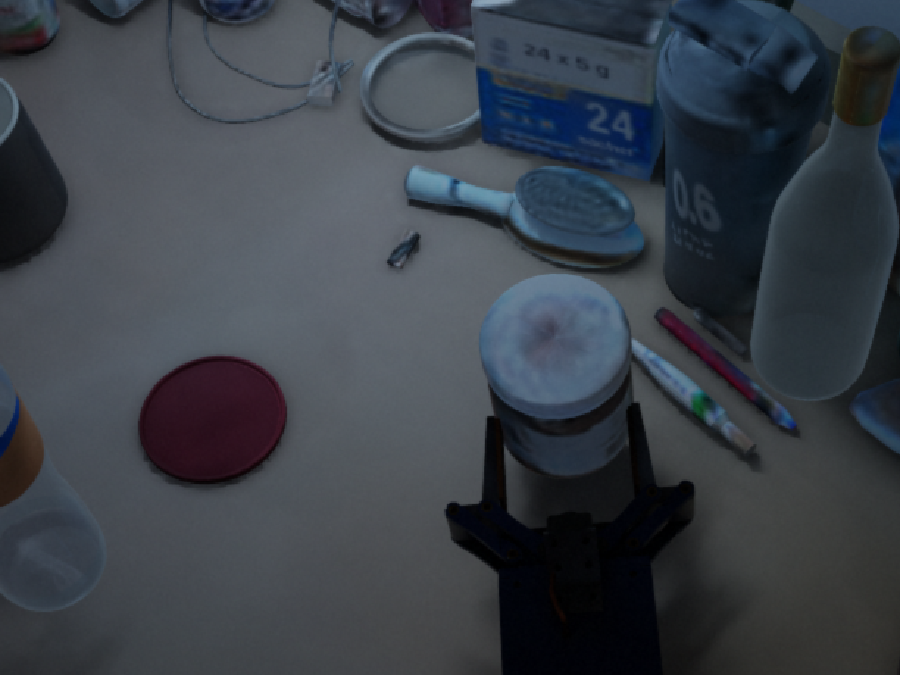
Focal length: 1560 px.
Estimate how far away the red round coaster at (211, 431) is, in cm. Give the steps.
True size ≈ 9.3 cm
Edge pixels: (140, 419), (286, 419)
Size in pixels = 286 - 140 = 146 px
Depth = focal length × true size / size in pixels = 1560 × 9.3 / 146 = 99.4 cm
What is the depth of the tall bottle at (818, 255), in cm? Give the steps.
True size ≈ 7.2 cm
Edge pixels: (766, 245), (891, 270)
Size in pixels = √((891 - 766)² + (270 - 245)²) = 127 px
Depth = focal length × true size / size in pixels = 1560 × 7.2 / 127 = 88.4 cm
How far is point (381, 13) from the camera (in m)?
1.139
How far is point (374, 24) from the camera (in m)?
1.142
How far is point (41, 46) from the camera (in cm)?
115.0
